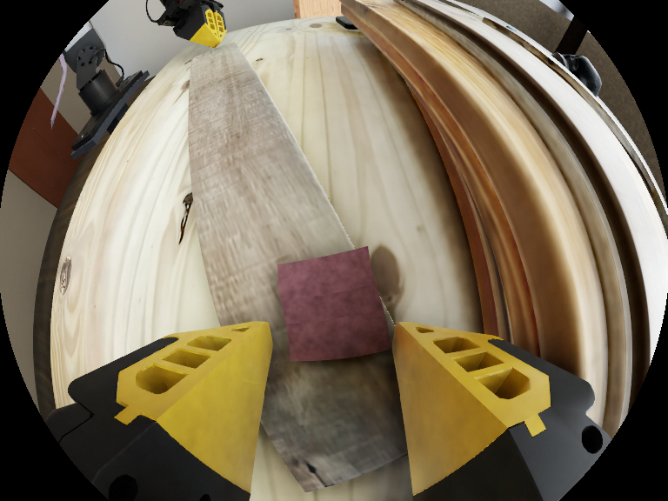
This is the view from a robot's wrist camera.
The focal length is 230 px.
1. Give the distance from the end effector fingertips to the spot at (198, 132).
(1) 0.160 m
(2) 0.290 m
1
2. Quick one: fingertip distance to the spot at (297, 183)?
(1) 0.154 m
(2) 0.074 m
2
3. What's the remaining forward stroke to the spot at (209, 71)?
(1) 0.250 m
(2) 0.174 m
2
